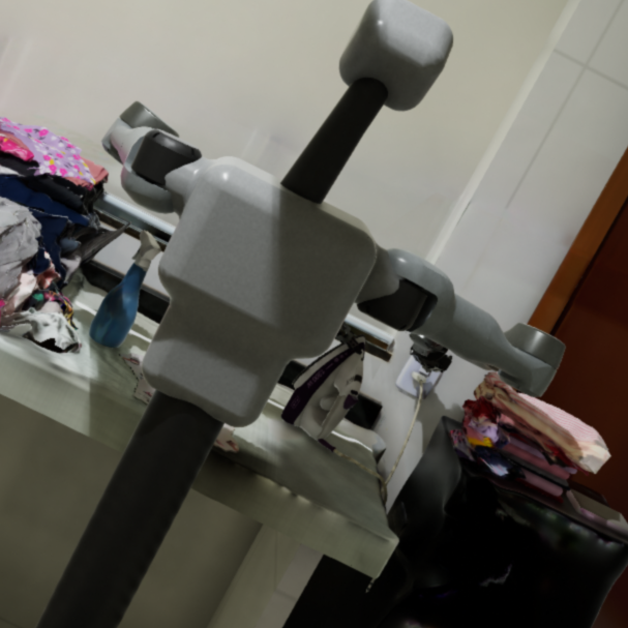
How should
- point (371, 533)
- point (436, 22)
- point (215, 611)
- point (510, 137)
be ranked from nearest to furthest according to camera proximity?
1. point (436, 22)
2. point (371, 533)
3. point (510, 137)
4. point (215, 611)

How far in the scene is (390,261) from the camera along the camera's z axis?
78.31 inches

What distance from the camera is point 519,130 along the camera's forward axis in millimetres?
2755

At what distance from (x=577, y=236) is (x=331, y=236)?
106.3cm

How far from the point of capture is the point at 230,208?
188.5 cm

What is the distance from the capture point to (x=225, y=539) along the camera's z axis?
295.9 cm

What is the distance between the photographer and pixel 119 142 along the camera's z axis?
7.097 ft

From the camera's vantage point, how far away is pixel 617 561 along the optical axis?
237.2cm

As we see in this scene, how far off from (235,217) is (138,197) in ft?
0.56

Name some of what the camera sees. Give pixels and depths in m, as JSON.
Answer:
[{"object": "lilac floral garment", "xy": [60, 162], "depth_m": 2.575}, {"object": "grey garment", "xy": [12, 235], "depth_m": 2.320}]

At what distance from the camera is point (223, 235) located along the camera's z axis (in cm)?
189.4

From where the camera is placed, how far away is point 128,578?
207.0 centimetres

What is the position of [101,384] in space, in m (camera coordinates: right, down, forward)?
(-0.396, 0.131, 2.273)

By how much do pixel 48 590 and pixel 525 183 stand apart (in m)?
1.50

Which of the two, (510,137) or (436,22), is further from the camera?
(510,137)

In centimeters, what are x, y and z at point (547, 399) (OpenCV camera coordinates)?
(54.1, 20.0, 289.8)

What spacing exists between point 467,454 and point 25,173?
42.29 inches
